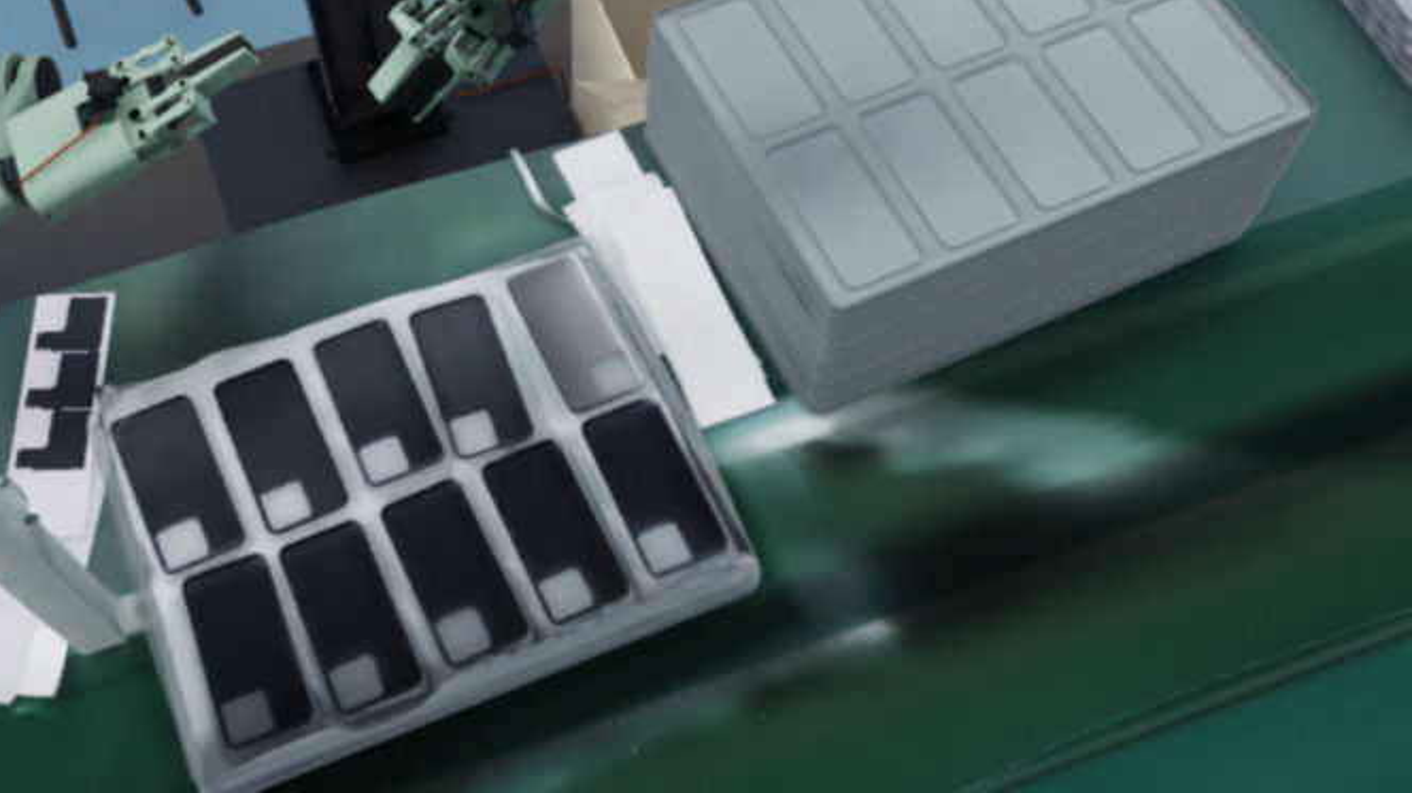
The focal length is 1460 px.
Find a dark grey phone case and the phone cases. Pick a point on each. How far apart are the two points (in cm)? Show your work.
Dark grey phone case: pixel (458, 364), depth: about 143.7 cm
Phone cases: pixel (551, 311), depth: about 146.5 cm
Offset in the image plane: about 10.5 cm
Depth offset = 146.5 - 143.7 = 2.8 cm
Straight-line distance = sqrt(offset in the image plane^2 + depth offset^2) = sqrt(10.5^2 + 2.8^2) = 10.9 cm
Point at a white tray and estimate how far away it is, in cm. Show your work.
Position in the image: (215, 764)
Opposite edges: (136, 602), (696, 423)
Span in the image = sqrt((696 - 136)^2 + (602 - 423)^2) = 588 px
Real span: about 54.5 cm
Depth = focal length * real span / span in the image = 1460 * 54.5 / 588 = 135.3 cm
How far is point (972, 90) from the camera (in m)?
1.417
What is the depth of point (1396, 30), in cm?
165.9
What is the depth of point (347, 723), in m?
1.271
